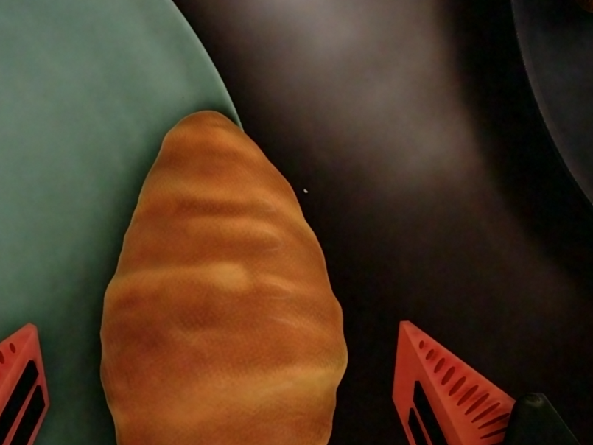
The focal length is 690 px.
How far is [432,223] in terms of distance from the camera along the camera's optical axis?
0.969ft

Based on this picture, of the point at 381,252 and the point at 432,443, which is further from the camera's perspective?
the point at 381,252

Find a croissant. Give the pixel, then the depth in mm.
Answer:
(211, 276), 177 mm

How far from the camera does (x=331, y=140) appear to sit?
27.5 cm

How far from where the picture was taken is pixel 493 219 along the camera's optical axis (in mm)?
314

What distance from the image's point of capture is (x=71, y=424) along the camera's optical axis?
203mm

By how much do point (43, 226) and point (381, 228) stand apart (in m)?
0.134

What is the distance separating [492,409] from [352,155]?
145 millimetres

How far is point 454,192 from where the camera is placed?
1.000 feet

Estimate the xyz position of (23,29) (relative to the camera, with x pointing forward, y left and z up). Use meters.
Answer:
(0.214, 0.086, 0.061)

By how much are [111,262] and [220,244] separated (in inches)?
1.95

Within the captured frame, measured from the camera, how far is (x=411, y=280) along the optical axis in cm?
28.5

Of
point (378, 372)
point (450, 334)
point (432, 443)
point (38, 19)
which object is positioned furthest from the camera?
point (450, 334)

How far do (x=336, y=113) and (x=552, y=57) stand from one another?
12.9cm

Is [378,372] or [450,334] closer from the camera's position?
[378,372]

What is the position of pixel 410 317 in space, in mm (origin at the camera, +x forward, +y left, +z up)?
(282, -46, -39)

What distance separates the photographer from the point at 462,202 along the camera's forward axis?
1.005 feet

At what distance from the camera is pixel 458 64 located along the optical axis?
0.318m
